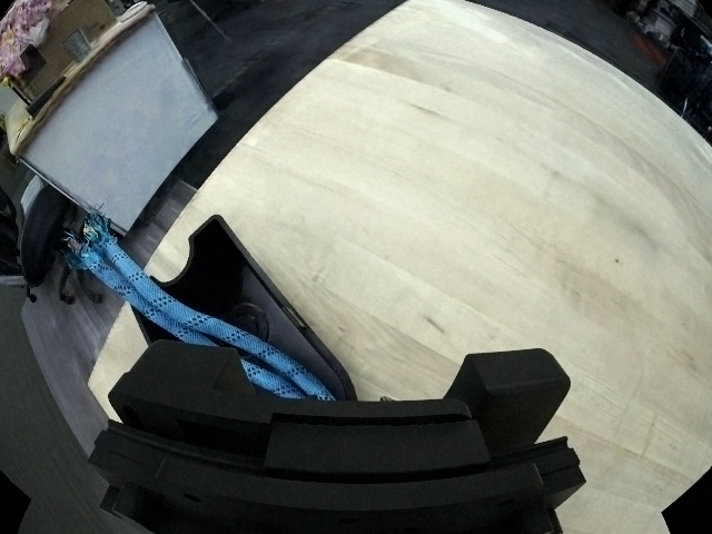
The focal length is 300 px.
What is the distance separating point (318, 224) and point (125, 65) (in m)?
1.329

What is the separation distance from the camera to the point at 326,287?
0.738 feet

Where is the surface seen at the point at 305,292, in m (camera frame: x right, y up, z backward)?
(-0.039, -0.019, -0.225)

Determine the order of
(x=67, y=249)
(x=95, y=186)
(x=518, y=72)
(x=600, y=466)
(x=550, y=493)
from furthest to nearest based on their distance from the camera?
(x=67, y=249) > (x=95, y=186) > (x=518, y=72) > (x=600, y=466) > (x=550, y=493)

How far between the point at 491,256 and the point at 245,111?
1.741 metres

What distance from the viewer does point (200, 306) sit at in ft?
0.667

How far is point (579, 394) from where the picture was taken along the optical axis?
6.94 inches

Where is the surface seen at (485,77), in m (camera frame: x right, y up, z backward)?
(0.159, 0.232, -0.291)

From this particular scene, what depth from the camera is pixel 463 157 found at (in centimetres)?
25.3

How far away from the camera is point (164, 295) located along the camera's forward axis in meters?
0.167

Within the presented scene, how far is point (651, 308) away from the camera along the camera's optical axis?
7.33 inches

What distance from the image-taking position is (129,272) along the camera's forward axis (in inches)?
6.43

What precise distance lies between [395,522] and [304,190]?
0.254 meters

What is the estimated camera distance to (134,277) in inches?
6.40

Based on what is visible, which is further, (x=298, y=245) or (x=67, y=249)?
(x=67, y=249)

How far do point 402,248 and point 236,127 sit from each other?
162.3cm

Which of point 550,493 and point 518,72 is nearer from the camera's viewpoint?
point 550,493

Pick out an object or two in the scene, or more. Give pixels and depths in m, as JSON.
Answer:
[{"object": "blue rope", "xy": [253, 345], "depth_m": 0.192}]
